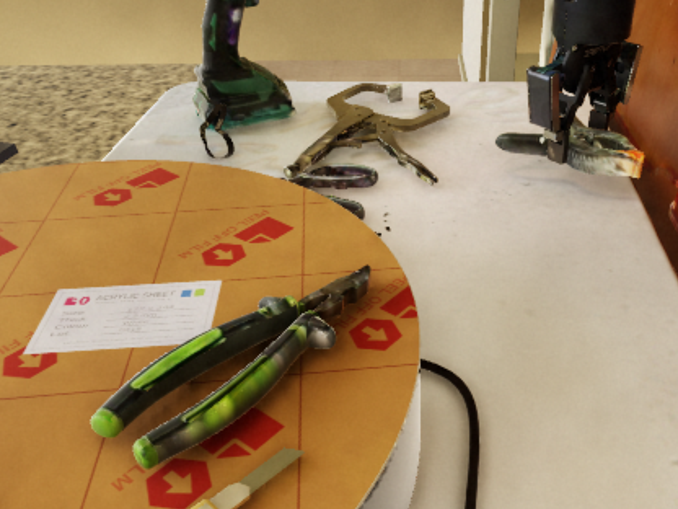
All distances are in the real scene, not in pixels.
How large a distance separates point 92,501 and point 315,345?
13.6 centimetres

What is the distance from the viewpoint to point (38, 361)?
414mm

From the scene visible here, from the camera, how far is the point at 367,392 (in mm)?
373

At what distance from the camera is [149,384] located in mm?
362

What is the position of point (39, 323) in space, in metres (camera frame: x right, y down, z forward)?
(-0.179, 0.042, 0.444)

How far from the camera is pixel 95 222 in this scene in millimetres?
545

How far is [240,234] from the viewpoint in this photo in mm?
518

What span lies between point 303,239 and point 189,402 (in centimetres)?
16.6

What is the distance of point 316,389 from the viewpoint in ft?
1.239

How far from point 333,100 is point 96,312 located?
0.527 m

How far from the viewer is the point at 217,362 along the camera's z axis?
1.288ft

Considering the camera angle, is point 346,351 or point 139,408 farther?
point 346,351

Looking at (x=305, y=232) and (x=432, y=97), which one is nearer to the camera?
(x=305, y=232)

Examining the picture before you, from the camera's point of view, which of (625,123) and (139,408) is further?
(625,123)

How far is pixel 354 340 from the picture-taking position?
40.9cm

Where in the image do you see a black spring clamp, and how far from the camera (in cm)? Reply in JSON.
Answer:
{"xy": [585, 144], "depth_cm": 68.6}

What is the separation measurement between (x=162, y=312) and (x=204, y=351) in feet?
0.245

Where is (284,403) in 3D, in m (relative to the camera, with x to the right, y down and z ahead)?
(-0.028, 0.078, 0.370)
